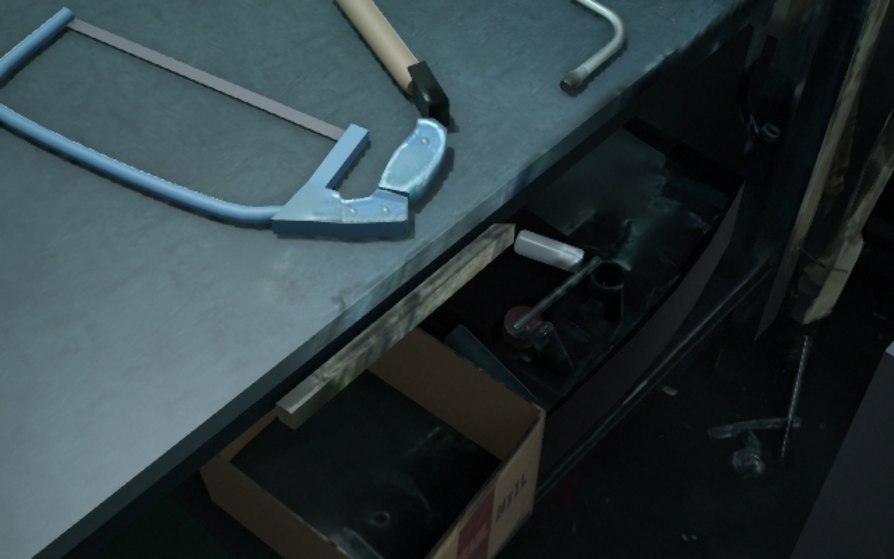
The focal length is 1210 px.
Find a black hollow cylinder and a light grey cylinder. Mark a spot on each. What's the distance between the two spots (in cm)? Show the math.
Black hollow cylinder: pixel (609, 292), depth ≈ 141.6 cm
Light grey cylinder: pixel (572, 262), depth ≈ 143.3 cm
Difference in the image plane ≈ 5.6 cm
Depth difference = 143.3 - 141.6 = 1.7 cm
Distance = √(difference in the image plane² + depth difference²) = √(5.6² + 1.7²) = 5.9 cm
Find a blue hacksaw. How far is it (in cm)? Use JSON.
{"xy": [347, 218], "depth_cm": 82.3}
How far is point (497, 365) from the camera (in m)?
1.388
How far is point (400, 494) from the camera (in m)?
1.348
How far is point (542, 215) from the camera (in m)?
1.573
